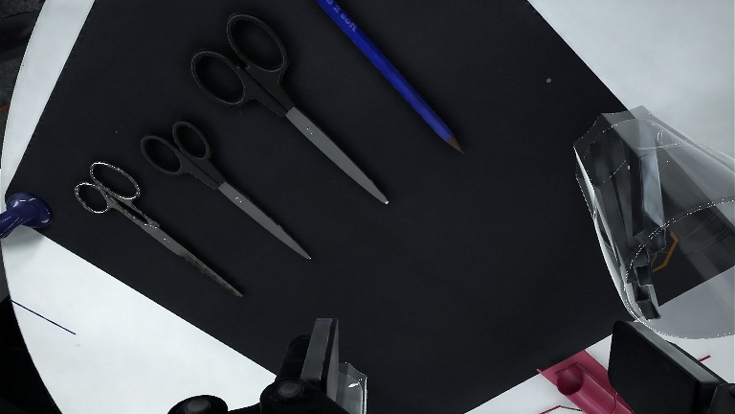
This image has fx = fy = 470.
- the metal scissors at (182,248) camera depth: 372 mm
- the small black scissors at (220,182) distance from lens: 333 mm
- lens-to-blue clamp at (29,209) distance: 359 mm
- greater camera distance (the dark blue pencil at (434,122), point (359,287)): point (359,287)
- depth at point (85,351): 468 mm
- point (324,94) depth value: 297 mm
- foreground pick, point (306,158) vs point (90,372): point (306,158)
